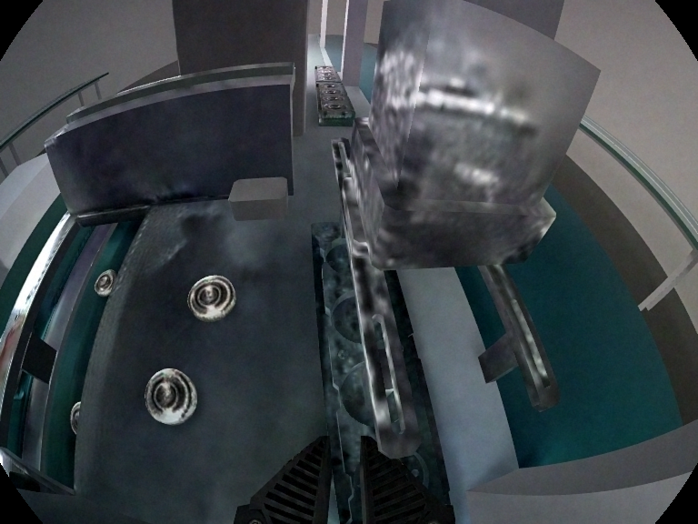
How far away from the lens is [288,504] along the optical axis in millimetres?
68

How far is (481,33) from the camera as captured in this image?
46 millimetres

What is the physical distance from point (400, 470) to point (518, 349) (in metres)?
0.069

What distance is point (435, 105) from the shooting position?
0.063 m

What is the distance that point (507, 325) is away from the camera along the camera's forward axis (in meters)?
0.107

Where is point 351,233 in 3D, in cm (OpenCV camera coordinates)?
(0.1, -1.2, 12.1)

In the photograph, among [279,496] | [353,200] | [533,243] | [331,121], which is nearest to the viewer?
[279,496]

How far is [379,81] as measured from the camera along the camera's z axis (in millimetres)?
98

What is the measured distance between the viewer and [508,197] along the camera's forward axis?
0.090 metres

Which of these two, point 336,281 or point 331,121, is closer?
point 336,281

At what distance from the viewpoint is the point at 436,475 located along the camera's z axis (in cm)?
10.1

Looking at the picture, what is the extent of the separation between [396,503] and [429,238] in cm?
9.5

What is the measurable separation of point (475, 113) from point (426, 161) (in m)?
0.021

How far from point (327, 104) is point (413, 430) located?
441 millimetres

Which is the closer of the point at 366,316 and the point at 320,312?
the point at 366,316

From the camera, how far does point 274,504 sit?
2.63 inches

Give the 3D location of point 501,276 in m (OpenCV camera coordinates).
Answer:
(0.074, 0.007, 0.121)
